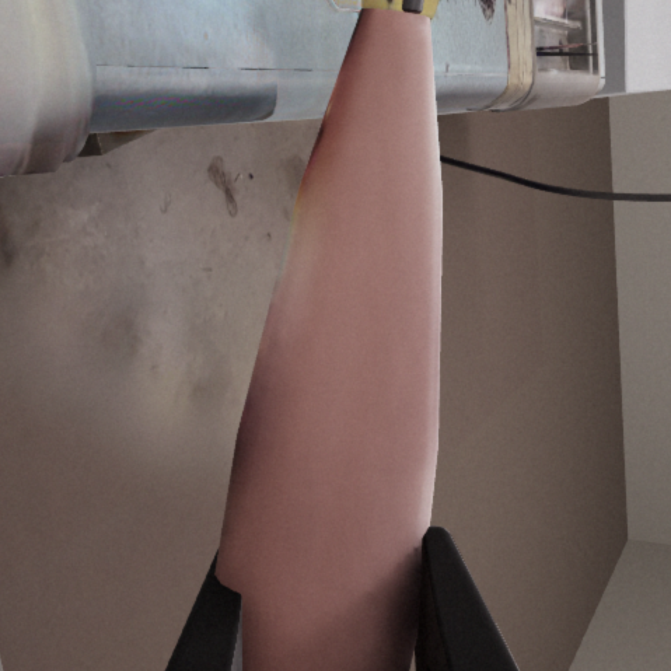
(1) Guess how far the spot at (418,370) is from the lens. Answer in feet.
Solution: 0.3 feet
(2) What is the direct line distance between the spot at (237,192) and the spot at (248,482) in feet?
Solution: 5.0 feet
(3) Which has more distance from the camera: the spot at (55,654) or the spot at (373,668)?
Solution: the spot at (55,654)
(4) How far is the spot at (192,320) from me, looking through this camera in feet?
Solution: 4.9 feet
(5) Where along the depth axis is the spot at (248,482), counting from the camera in feet?
Solution: 0.3 feet
(6) Are the camera and the spot at (237,192) separated by more than 6.8 feet? Answer yes or no.
Solution: no
